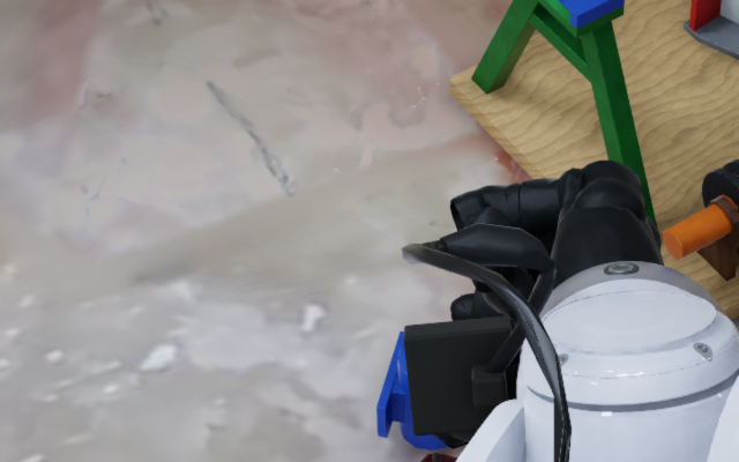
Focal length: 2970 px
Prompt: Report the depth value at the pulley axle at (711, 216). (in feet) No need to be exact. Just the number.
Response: 4

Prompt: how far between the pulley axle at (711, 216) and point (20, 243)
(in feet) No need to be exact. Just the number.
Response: 1

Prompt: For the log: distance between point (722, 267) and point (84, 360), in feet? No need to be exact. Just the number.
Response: 1

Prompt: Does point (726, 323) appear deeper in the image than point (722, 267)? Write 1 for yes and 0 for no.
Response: 0

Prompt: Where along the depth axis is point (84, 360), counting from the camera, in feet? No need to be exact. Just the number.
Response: 4

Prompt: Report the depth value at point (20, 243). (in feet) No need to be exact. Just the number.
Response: 4

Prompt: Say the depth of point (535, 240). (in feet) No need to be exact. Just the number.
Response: 3

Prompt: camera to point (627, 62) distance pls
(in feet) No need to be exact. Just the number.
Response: 5

